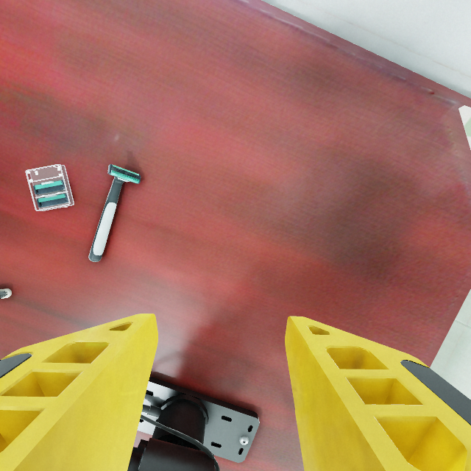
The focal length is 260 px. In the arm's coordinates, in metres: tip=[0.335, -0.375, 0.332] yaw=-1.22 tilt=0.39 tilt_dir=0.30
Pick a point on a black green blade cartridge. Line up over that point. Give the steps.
Black green blade cartridge: pixel (129, 177)
Where the gripper would land: (225, 243)
Offset right in the image: about -0.117 m
Offset up in the image: about 0.080 m
Image right, in the arm's axes = (cos(yaw), sin(yaw)) = (cos(-1.22), sin(-1.22)) = (0.344, -0.939)
Image up, in the arm's axes = (-sin(yaw), cos(yaw)) = (0.939, 0.344)
Move = offset right * image right + offset up * image up = -0.117 * (0.344, -0.939) + 0.080 * (0.939, 0.344) = (0.035, 0.137) m
Target = tip + move = (0.335, -0.375) + (0.035, 0.137) = (0.370, -0.238) m
Length of the move = sqrt(0.035^2 + 0.137^2) = 0.141 m
Lined up already (within 0.02 m)? 0.141 >= 0.02, so no
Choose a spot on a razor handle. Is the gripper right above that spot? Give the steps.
Razor handle: pixel (93, 252)
Where the gripper would land: (225, 243)
Offset right in the image: about -0.163 m
Offset up in the image: about -0.011 m
Image right, in the arm's axes = (cos(yaw), sin(yaw)) = (cos(-1.22), sin(-1.22)) = (0.344, -0.939)
Image up, in the arm's axes = (-sin(yaw), cos(yaw)) = (0.939, 0.344)
Move = offset right * image right + offset up * image up = -0.163 * (0.344, -0.939) + (-0.011) * (0.939, 0.344) = (-0.066, 0.149) m
Target = tip + move = (0.335, -0.375) + (-0.066, 0.149) = (0.269, -0.226) m
Length of the move = sqrt((-0.066)^2 + 0.149^2) = 0.163 m
Lined up (within 0.02 m)? 0.163 >= 0.02, so no
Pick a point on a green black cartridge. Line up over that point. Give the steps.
Green black cartridge: pixel (45, 203)
Where the gripper would land: (225, 243)
Offset right in the image: about -0.224 m
Offset up in the image: about 0.048 m
Image right, in the arm's axes = (cos(yaw), sin(yaw)) = (cos(-1.22), sin(-1.22)) = (0.344, -0.939)
Image up, in the arm's axes = (-sin(yaw), cos(yaw)) = (0.939, 0.344)
Move = offset right * image right + offset up * image up = -0.224 * (0.344, -0.939) + 0.048 * (0.939, 0.344) = (-0.032, 0.227) m
Target = tip + move = (0.335, -0.375) + (-0.032, 0.227) = (0.303, -0.148) m
Length of the move = sqrt((-0.032)^2 + 0.227^2) = 0.229 m
Lined up already (within 0.02 m)? 0.229 >= 0.02, so no
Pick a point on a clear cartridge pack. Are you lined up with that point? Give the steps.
Clear cartridge pack: pixel (42, 175)
Where the gripper would land: (225, 243)
Offset right in the image: about -0.229 m
Offset up in the image: about 0.083 m
Image right, in the arm's axes = (cos(yaw), sin(yaw)) = (cos(-1.22), sin(-1.22)) = (0.344, -0.939)
Image up, in the arm's axes = (-sin(yaw), cos(yaw)) = (0.939, 0.344)
Move = offset right * image right + offset up * image up = -0.229 * (0.344, -0.939) + 0.083 * (0.939, 0.344) = (-0.001, 0.244) m
Target = tip + move = (0.335, -0.375) + (-0.001, 0.244) = (0.334, -0.131) m
Length of the move = sqrt((-0.001)^2 + 0.244^2) = 0.244 m
Lined up (within 0.02 m)? 0.244 >= 0.02, so no
